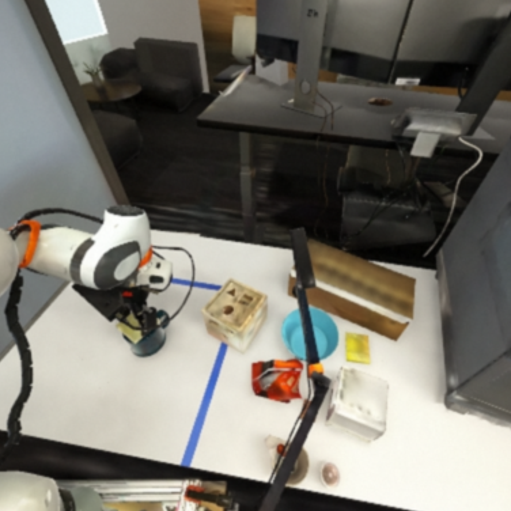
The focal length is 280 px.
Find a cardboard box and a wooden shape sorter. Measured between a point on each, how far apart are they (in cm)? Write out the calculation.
Cardboard box: pixel (375, 298), depth ≈ 87.9 cm
Wooden shape sorter: pixel (241, 313), depth ≈ 81.6 cm
Difference in the image plane ≈ 41.6 cm
Depth difference = 87.9 - 81.6 = 6.3 cm
Total distance = √(difference in the image plane² + depth difference²) = √(41.6² + 6.3²) = 42.1 cm
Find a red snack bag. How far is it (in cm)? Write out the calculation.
Location: (275, 388)
Opposite edges: (251, 381), (298, 381)
Span in the image = 298 - 251 = 47 px
Actual span ≈ 13.2 cm
Distance from the camera = focal length × actual span / span in the image = 280 × 13.2 / 47 = 78.6 cm
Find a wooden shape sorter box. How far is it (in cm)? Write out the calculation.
Location: (224, 328)
Opposite edges: (219, 339), (251, 287)
Span in the image = √((251 - 219)² + (339 - 287)²) = 61 px
Actual span ≈ 19.2 cm
Distance from the camera = focal length × actual span / span in the image = 280 × 19.2 / 61 = 88.1 cm
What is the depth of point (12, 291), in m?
0.393
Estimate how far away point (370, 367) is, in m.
0.862
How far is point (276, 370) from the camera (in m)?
0.773
